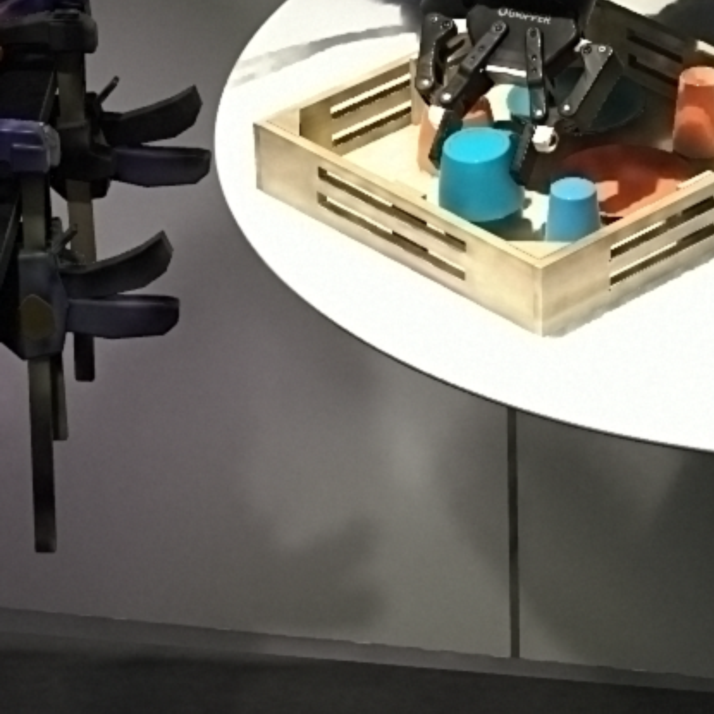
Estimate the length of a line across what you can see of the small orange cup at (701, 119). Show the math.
True size ≈ 6.3 cm
Edge pixels: (701, 67), (701, 158)
Size in pixels = 158 - 67 = 91 px
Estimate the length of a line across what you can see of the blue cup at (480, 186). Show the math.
True size ≈ 6.4 cm
Edge pixels: (480, 127), (480, 221)
Size in pixels = 221 - 127 = 94 px
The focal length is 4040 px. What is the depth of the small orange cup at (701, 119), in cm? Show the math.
Distance from the camera = focal length * true size / size in pixels = 4040 * 6.3 / 91 = 279.7 cm
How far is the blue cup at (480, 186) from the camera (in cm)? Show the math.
Distance from the camera = focal length * true size / size in pixels = 4040 * 6.4 / 94 = 275.1 cm
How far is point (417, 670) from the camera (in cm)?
408.4
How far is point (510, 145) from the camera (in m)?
2.658
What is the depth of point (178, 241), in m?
3.897
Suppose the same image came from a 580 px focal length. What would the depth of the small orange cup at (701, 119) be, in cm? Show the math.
Distance from the camera = focal length * true size / size in pixels = 580 * 6.3 / 91 = 40.2 cm
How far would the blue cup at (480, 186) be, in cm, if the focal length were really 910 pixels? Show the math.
Distance from the camera = focal length * true size / size in pixels = 910 * 6.4 / 94 = 62.0 cm
